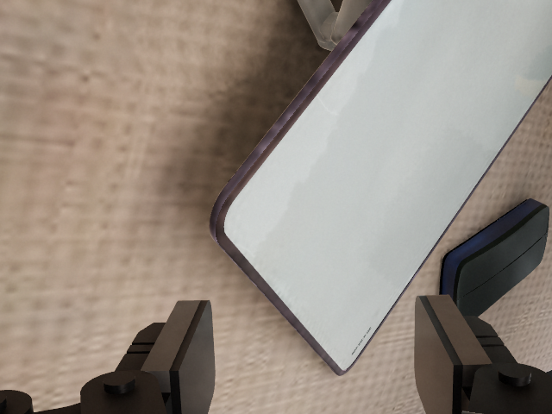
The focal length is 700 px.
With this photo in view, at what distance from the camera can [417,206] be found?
380 mm

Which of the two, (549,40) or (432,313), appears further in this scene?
(549,40)

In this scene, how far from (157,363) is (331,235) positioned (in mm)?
194

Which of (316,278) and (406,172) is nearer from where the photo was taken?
(316,278)

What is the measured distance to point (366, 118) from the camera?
28.3 cm

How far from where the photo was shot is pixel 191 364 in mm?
129

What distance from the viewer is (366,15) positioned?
249mm

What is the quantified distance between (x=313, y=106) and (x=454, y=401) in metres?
0.148

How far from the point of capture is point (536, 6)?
1.251 feet

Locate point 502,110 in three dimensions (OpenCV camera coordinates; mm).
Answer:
(137, -58, 419)

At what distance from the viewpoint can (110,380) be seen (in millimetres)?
110

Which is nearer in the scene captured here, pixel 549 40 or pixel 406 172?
pixel 406 172

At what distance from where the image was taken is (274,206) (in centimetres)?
25.9

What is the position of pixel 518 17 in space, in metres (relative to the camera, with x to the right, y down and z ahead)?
(0.129, -0.100, 0.367)

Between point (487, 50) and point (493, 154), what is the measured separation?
0.359 ft

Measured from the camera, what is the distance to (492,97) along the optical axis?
1.292ft

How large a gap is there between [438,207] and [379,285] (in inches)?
2.39

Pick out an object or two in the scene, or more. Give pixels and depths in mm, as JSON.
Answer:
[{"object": "white board", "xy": [382, 153], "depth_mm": 312}, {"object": "black block", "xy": [491, 247], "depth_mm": 461}]
